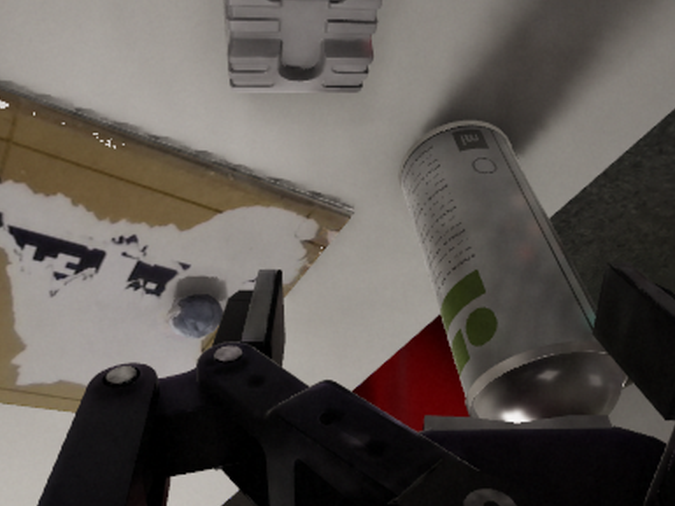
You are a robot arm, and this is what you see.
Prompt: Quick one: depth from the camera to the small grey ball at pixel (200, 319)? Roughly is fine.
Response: 37 cm

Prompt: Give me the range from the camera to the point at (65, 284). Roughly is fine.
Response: 36 cm

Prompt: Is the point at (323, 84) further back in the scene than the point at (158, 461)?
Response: Yes

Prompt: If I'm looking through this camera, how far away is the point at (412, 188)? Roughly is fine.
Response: 30 cm

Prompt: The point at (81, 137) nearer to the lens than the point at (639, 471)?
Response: No

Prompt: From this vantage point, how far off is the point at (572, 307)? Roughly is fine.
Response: 23 cm

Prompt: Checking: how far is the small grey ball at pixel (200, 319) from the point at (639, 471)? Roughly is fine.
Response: 31 cm

